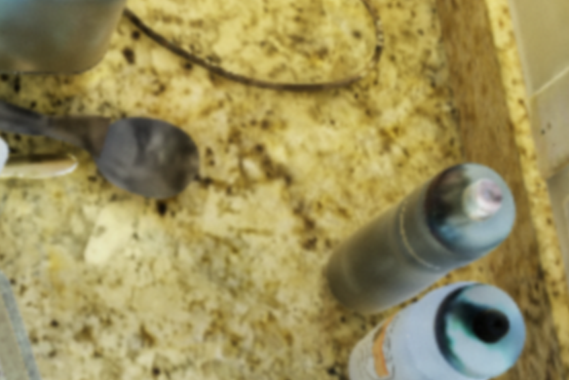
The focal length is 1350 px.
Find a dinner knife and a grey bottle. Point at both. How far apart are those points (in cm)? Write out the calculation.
Dinner knife: at (50, 167), depth ≈ 112.1 cm
Grey bottle: at (372, 274), depth ≈ 106.5 cm
Gap in the image plane ≈ 27.6 cm
Depth gap = 112.1 - 106.5 = 5.6 cm
Straight-line distance = sqrt(gap in the image plane^2 + depth gap^2) = sqrt(27.6^2 + 5.6^2) = 28.2 cm
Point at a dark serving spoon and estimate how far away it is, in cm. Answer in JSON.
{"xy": [167, 157], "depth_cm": 114.9}
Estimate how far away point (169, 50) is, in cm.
118.5
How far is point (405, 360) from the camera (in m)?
1.013
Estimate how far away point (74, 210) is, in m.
1.124
